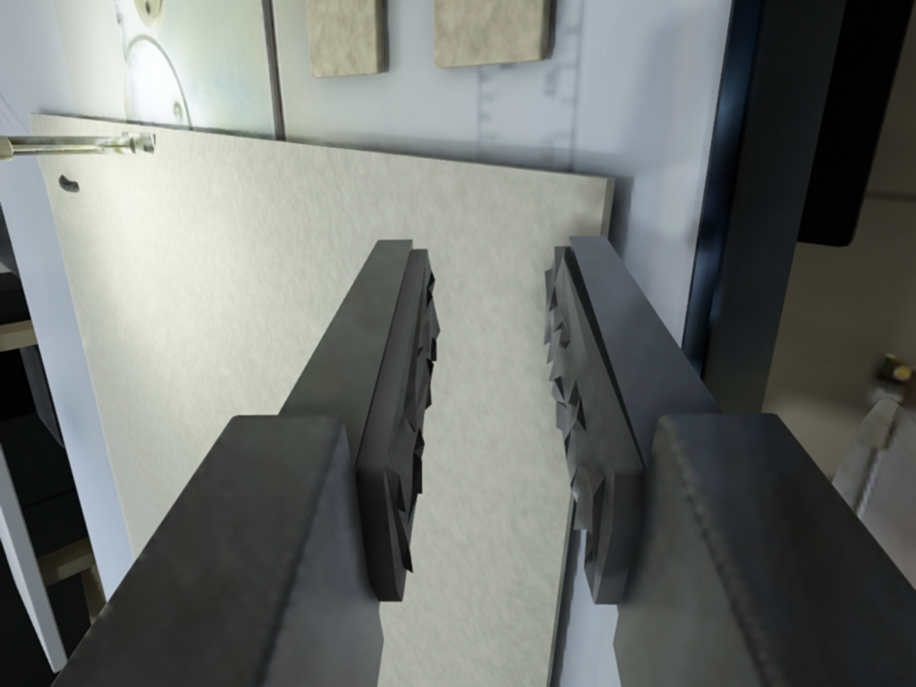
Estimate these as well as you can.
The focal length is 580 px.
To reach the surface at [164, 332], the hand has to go left.
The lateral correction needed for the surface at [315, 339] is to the left.
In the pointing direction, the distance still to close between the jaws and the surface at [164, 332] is 13 centimetres.
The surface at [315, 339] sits 15 centimetres from the camera.
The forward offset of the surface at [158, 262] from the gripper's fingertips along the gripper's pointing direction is 13 centimetres.
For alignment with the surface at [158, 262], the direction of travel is left.
